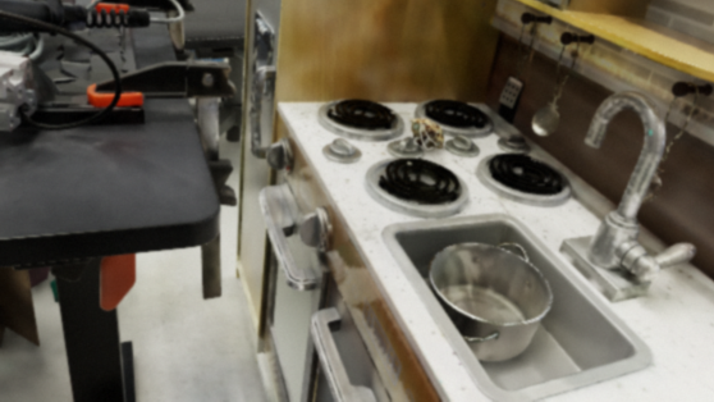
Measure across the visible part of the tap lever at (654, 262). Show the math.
True size ≈ 7.0 cm
Edges: (622, 265), (689, 260)
Apparent size = sqrt((689 - 622)^2 + (265 - 260)^2) = 67 px
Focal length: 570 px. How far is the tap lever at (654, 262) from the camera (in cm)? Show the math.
Distance = focal length * true size / apparent size = 570 * 7.0 / 67 = 59.6 cm
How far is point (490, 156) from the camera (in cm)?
82.3
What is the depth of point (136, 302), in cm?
123.3
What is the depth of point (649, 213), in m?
0.73
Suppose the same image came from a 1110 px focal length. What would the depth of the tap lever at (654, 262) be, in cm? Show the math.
Distance = focal length * true size / apparent size = 1110 * 7.0 / 67 = 116.0 cm
